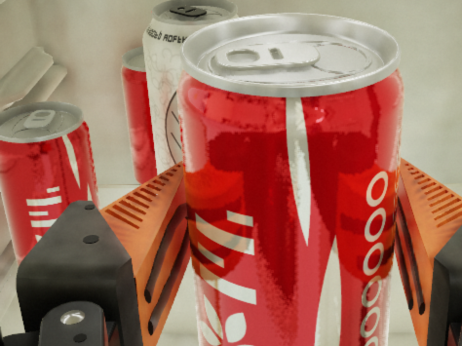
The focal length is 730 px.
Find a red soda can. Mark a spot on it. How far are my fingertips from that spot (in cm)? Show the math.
Where the fingertips would meet: pixel (293, 202), depth ≈ 21.3 cm
Red soda can: pixel (310, 233), depth ≈ 16.7 cm
Forward = object depth − fingertip depth = 16.7 − 21.3 = -4.6 cm
Right of the fingertips ≈ 0.5 cm
Down from the fingertips ≈ 0.4 cm
Total distance = √(forward² + right² + down²) = √((-4.6)² + 0.5² + 0.4²) = 4.6 cm
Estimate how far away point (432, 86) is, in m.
0.576
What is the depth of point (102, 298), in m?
0.145
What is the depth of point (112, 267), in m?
0.146
